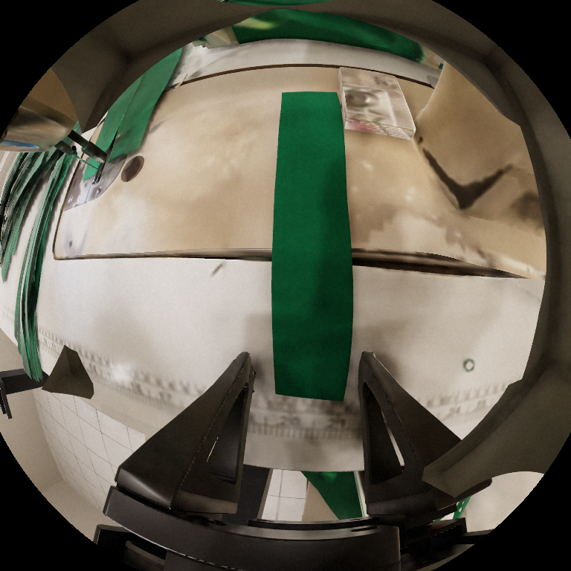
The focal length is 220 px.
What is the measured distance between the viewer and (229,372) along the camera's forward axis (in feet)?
0.27

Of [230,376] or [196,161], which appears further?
[196,161]

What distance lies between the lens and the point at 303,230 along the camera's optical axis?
0.11m

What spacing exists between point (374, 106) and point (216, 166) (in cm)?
11.1

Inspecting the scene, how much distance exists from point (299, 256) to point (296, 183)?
0.137 feet

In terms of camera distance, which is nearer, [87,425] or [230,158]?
[230,158]

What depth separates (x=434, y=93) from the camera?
73mm

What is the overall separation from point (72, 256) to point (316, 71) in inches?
10.42

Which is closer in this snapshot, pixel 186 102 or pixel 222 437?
pixel 222 437

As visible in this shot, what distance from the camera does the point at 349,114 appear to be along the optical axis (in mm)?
103

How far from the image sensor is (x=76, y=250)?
0.421ft

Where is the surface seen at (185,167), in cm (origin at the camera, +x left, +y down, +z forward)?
(6.7, -7.9, 12.3)

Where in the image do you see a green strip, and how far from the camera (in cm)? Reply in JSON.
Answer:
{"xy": [325, 238], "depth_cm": 10.8}

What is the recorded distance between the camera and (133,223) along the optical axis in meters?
0.12

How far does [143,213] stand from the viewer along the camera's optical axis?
0.12 metres

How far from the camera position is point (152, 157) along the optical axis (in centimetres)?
12.8

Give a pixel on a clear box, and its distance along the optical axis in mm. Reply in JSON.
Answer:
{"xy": [361, 102], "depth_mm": 103}

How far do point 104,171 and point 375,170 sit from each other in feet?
0.73

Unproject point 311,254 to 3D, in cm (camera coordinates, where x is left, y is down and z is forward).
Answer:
(-1.3, -1.5, 10.8)
